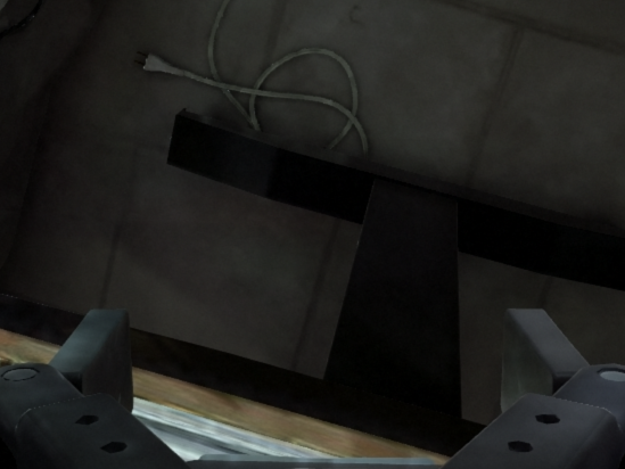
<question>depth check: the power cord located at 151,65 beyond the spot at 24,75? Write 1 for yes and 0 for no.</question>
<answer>1</answer>
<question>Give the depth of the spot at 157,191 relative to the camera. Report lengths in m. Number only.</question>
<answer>1.28</answer>
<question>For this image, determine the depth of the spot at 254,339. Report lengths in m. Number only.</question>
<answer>1.34</answer>
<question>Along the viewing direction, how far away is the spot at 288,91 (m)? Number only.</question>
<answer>1.20</answer>
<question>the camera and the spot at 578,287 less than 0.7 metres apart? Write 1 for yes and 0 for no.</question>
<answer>0</answer>
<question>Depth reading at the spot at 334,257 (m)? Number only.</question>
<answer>1.28</answer>
